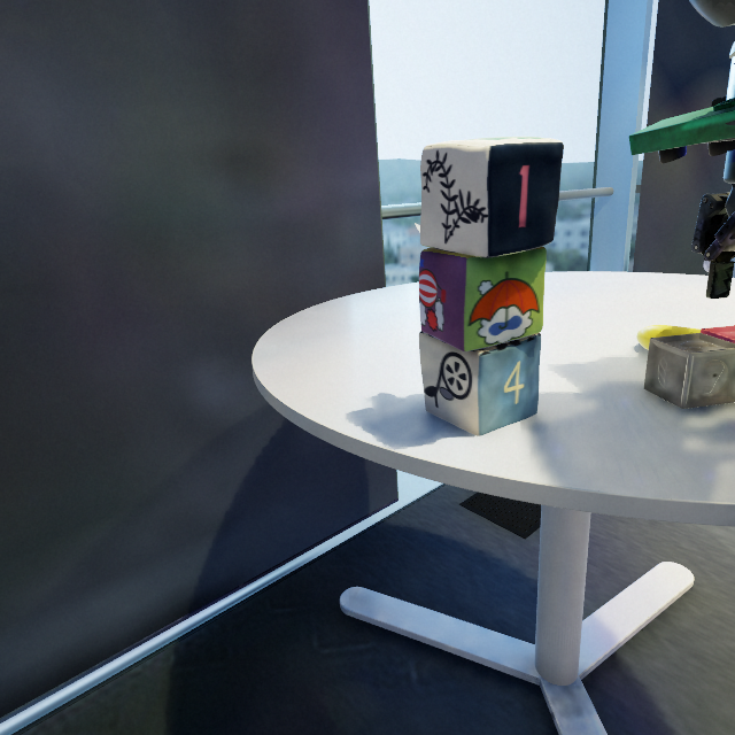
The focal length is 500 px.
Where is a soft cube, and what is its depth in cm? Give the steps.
Location: (490, 376)
Edges: (422, 383), (539, 385)
Apparent size = √((539 - 422)² + (385 - 383)²) = 117 px
Actual size ≈ 10.5 cm
Distance from the camera = focal length × actual size / apparent size = 500 × 10.5 / 117 = 44.9 cm
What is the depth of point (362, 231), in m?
1.29
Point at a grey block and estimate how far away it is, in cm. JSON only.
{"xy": [685, 356], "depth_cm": 44.7}
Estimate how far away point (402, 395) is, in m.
0.53
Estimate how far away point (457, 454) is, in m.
0.40
